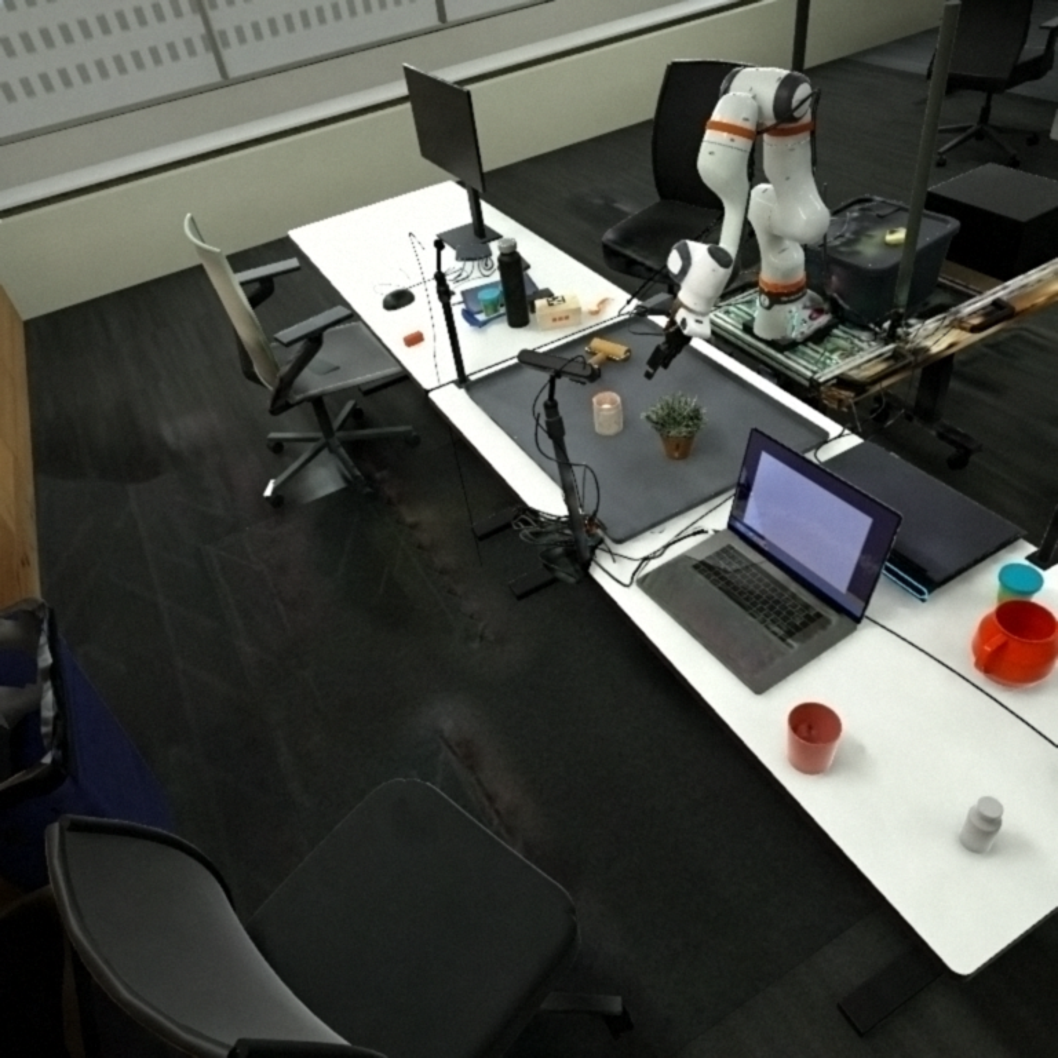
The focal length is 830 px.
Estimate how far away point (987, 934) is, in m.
1.151
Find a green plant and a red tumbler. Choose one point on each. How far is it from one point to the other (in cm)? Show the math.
Green plant: pixel (674, 427), depth ≈ 192.3 cm
Red tumbler: pixel (813, 732), depth ≈ 139.3 cm
Offset across the image ≈ 59.2 cm
Depth offset = 192.3 − 139.3 = 53.0 cm
Straight-line distance = √(offset across the image² + depth offset²) = √(59.2² + 53.0²) = 79.5 cm
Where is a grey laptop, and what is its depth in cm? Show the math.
Location: (795, 579)
Edge pixels: (709, 652), (842, 478)
Span in pixels = √((842 − 709)² + (652 − 478)²) = 219 px
True span ≈ 40.2 cm
Depth = focal length × true span / span in pixels = 830 × 40.2 / 219 = 152.4 cm
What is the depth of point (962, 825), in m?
1.239
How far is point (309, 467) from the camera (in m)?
3.484
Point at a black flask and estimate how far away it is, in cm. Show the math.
Location: (514, 284)
Edge pixels: (508, 253), (520, 327)
Span in pixels = √((520 − 508)² + (327 − 253)²) = 75 px
True span ≈ 23.4 cm
Depth = focal length × true span / span in pixels = 830 × 23.4 / 75 = 259.0 cm
